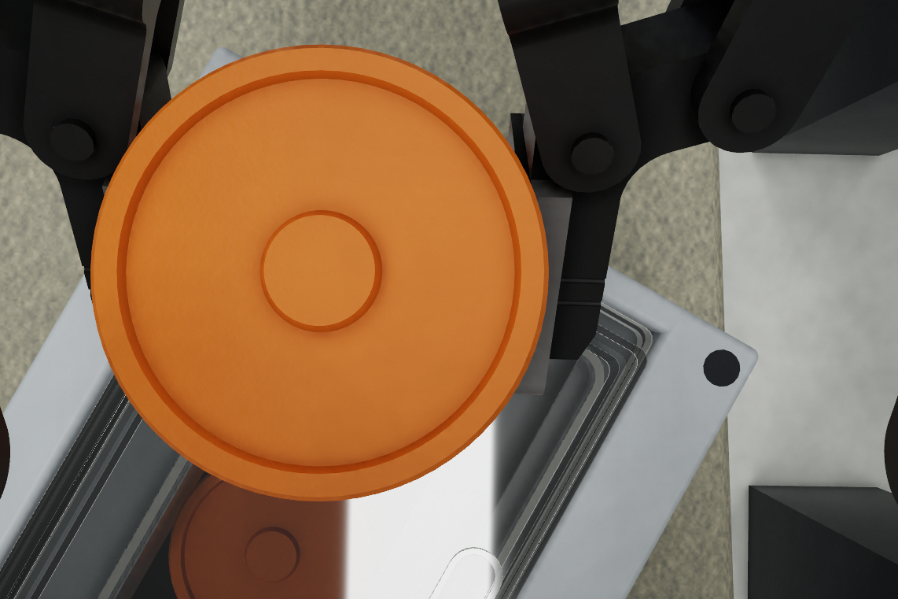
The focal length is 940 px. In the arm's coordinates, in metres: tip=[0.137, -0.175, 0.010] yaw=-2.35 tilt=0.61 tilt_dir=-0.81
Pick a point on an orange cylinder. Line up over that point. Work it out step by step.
Orange cylinder: pixel (339, 194)
Spot straight below the gripper: (444, 340)
Offset right in the image ≈ -0.011 m
Offset up in the image ≈ 0.016 m
Image right, in the arm's axes = (cos(yaw), sin(yaw)) = (cos(-2.35), sin(-2.35)) = (-0.703, -0.711)
Image up, in the arm's axes = (-sin(yaw), cos(yaw)) = (0.711, -0.703)
Move = offset right × image right + offset up × image up = -0.011 × (-0.703, -0.711) + 0.016 × (0.711, -0.703) = (0.019, -0.003) m
New position = tip + move = (0.137, -0.175) + (0.019, -0.003) = (0.156, -0.178) m
Distance to move = √(0.019² + (-0.003)²) = 0.019 m
Lined up to begin with (within 0.02 m)? 0.019 < 0.02, so yes
